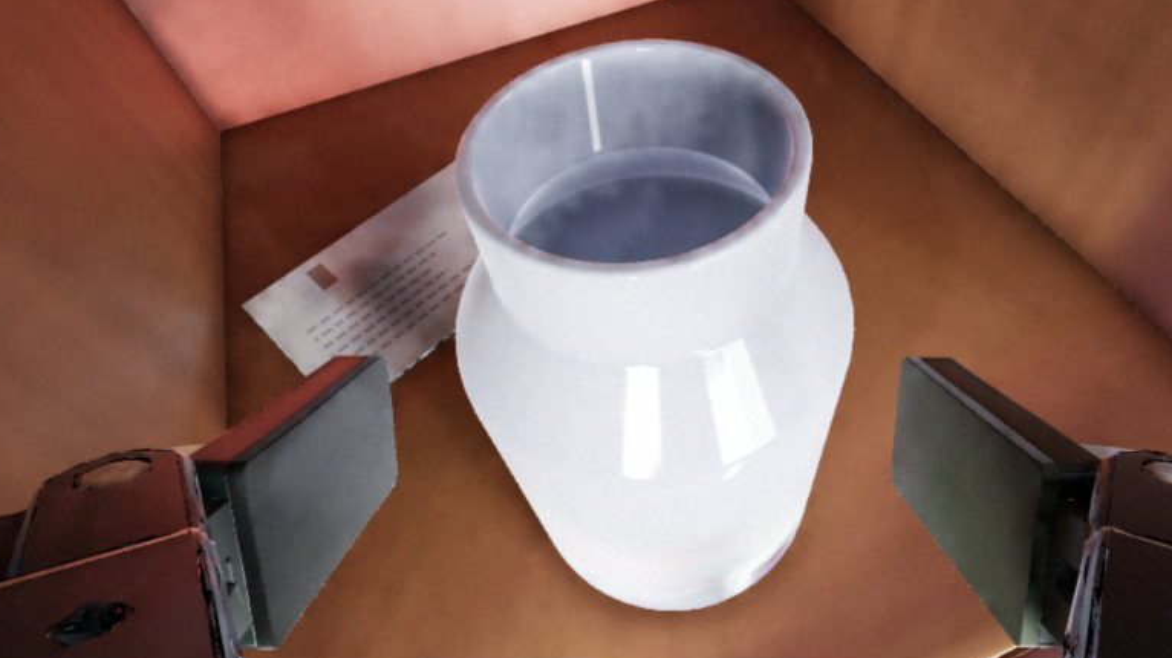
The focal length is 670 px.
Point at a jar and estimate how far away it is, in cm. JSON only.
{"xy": [612, 250], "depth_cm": 19.3}
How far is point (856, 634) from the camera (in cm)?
19.5
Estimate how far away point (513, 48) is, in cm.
39.6
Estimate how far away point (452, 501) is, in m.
0.231
